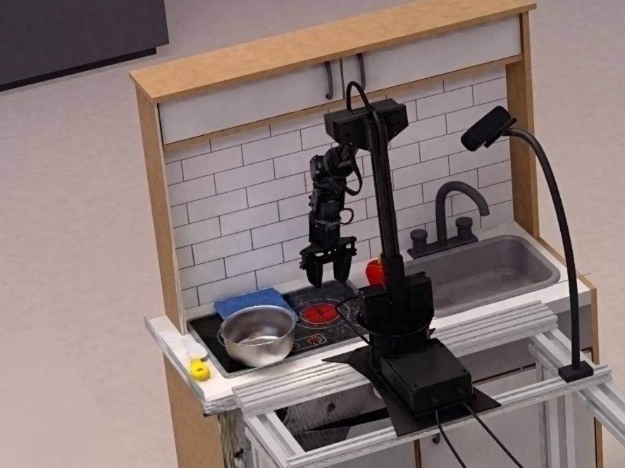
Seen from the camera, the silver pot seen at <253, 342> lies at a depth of 12.5 ft.
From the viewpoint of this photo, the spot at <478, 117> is 13.0 ft away.
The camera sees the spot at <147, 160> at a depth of 12.4 ft.
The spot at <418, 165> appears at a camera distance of 13.0 ft.
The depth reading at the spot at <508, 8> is 12.5 ft.
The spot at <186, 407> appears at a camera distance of 12.7 ft.
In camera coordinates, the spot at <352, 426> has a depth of 12.4 ft.
